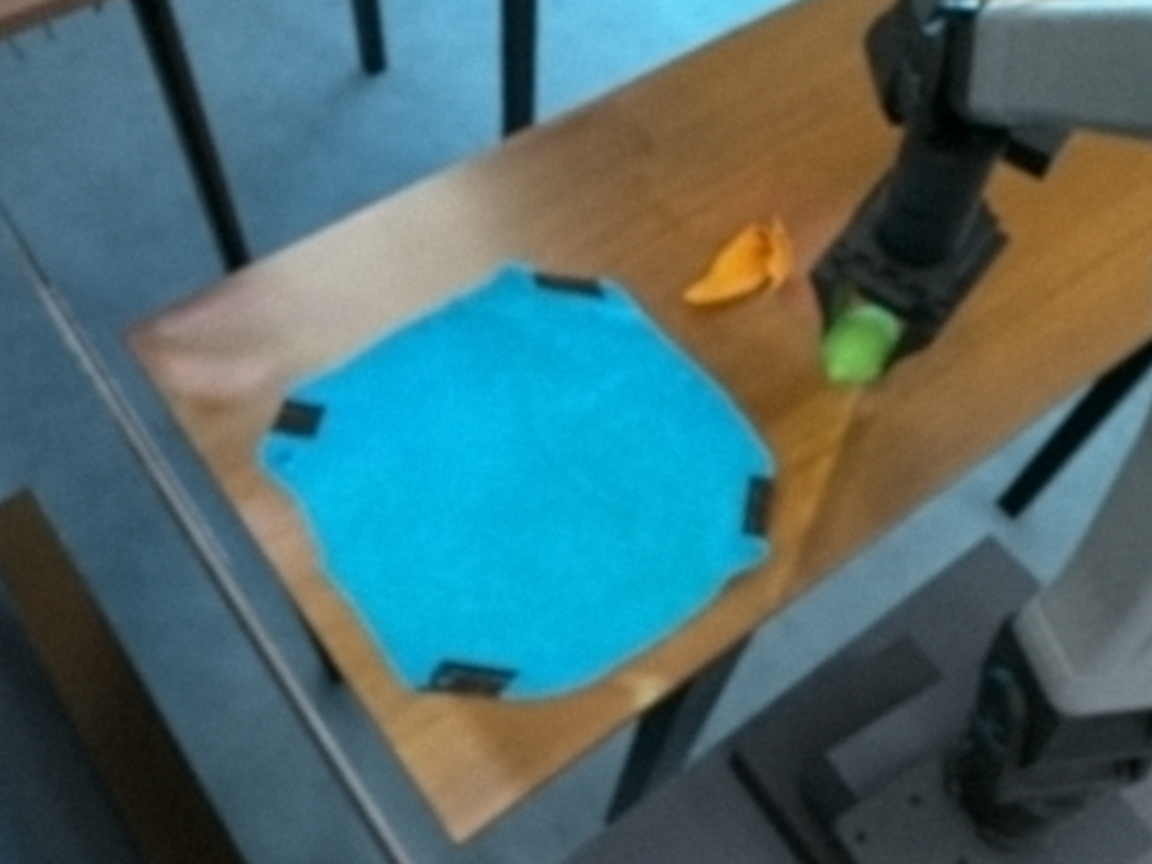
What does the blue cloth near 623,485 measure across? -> From the image, the width of the blue cloth near 623,485 is estimated at 31.5 cm.
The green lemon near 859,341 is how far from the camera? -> The estimated depth of the green lemon near 859,341 from the camera is 76.0 cm.
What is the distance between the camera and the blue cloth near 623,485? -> The blue cloth near 623,485 is at a depth of 78.8 cm.
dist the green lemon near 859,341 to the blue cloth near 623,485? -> From the green lemon near 859,341 to the blue cloth near 623,485 it is 19.3 cm.
